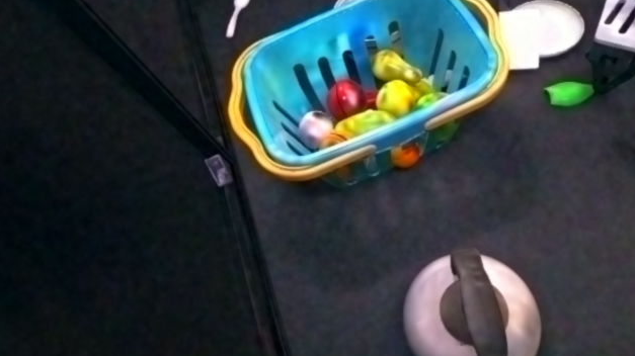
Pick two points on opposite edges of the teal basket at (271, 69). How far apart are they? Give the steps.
Actual size ≈ 27.7 cm
Edge pixels: (242, 140), (500, 28)
Apparent size = √((500 − 242)² + (140 − 28)²) = 281 px
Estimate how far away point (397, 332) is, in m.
0.396
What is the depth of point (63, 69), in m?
0.277
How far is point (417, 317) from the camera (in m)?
0.345
